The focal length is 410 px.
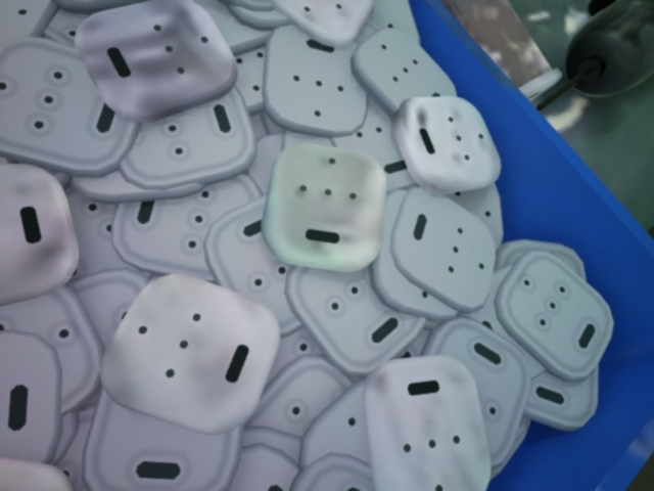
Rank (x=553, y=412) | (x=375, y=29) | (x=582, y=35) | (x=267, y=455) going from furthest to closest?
(x=582, y=35) → (x=375, y=29) → (x=553, y=412) → (x=267, y=455)

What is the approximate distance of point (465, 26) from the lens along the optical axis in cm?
15.0

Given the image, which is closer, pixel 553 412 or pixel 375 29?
pixel 553 412

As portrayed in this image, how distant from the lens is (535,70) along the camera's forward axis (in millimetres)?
154

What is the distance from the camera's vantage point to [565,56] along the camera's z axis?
0.199 m

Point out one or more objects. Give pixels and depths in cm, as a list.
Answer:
- small plate (314,216): 10.8 cm

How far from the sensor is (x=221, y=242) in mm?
106

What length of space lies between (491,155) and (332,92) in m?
0.055

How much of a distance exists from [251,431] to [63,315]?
5.0cm

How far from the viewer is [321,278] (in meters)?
0.107

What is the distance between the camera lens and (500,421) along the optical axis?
0.359 feet

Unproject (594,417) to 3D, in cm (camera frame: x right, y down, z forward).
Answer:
(7.5, 4.9, 11.6)

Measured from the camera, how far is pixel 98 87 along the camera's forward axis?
0.102m

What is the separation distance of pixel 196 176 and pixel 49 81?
0.135ft

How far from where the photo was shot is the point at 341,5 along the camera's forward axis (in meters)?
0.131

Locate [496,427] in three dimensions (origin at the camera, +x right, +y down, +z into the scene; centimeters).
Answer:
(4.5, 4.8, 10.9)

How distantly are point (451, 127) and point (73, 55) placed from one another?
106 mm

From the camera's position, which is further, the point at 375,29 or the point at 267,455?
the point at 375,29
